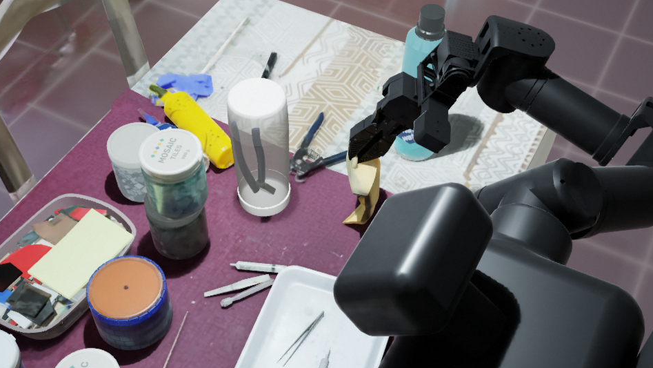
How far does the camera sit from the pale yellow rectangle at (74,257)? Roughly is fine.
approximately 5 ft
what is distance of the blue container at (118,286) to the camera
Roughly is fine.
approximately 4 ft
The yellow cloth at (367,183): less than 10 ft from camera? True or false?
true
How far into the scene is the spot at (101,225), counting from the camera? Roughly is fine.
approximately 5 ft
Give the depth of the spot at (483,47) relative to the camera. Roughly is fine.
approximately 4 ft
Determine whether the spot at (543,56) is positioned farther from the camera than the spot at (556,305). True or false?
true
